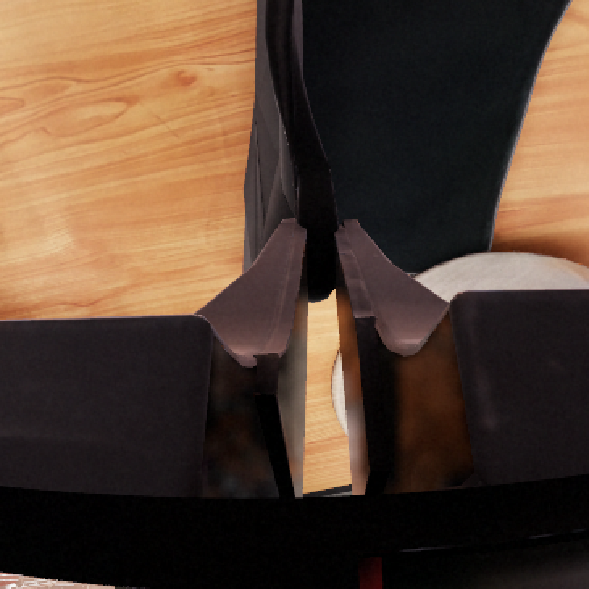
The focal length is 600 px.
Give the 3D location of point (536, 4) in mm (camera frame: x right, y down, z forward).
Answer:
(119, -142, 257)

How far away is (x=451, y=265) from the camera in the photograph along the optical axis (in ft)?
1.146

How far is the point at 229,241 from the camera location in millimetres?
331

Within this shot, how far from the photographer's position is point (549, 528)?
0.028 metres

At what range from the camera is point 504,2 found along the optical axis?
0.835 feet

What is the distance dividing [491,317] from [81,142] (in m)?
0.283

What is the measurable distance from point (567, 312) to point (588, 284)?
1.191 ft

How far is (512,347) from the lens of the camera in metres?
0.034

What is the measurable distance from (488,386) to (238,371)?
2.1cm

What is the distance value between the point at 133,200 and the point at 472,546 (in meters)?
0.298

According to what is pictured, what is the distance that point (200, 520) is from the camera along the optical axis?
30mm

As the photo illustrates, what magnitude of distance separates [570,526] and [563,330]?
0.012m

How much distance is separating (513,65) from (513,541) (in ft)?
0.968

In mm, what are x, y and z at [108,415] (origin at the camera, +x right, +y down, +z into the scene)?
(-11, 7, 33)

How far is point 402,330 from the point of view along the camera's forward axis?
0.247 ft

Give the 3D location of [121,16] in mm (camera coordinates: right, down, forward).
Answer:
(-78, -124, 245)

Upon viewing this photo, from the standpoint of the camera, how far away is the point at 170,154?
293 millimetres

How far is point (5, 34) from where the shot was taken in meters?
0.239
